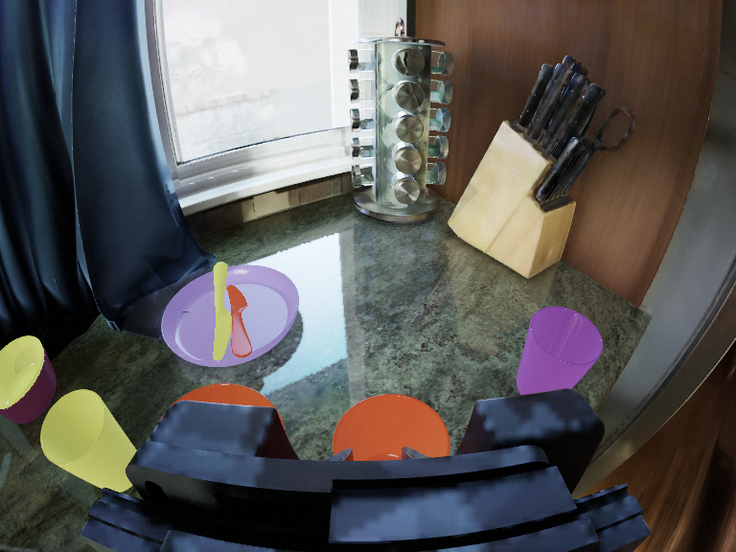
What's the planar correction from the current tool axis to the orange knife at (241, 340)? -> left by 14.2 cm and down by 5.9 cm
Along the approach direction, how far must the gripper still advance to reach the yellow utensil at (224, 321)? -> 24.7 cm
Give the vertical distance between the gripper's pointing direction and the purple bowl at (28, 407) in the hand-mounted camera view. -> down by 9.8 cm
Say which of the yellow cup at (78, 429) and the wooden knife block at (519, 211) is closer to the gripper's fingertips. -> the yellow cup
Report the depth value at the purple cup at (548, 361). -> 26.1 cm
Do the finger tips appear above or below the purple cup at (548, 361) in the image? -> below
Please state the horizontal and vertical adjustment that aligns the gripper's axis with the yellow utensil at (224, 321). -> left by 18.3 cm and down by 6.2 cm
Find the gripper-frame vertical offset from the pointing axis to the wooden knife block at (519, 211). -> up by 6.0 cm
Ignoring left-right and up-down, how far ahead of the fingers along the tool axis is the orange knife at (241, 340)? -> 19.7 cm
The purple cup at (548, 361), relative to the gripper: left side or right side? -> right
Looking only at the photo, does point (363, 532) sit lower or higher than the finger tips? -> lower
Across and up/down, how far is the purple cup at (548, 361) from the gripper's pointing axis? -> right by 15.2 cm and down by 3.1 cm
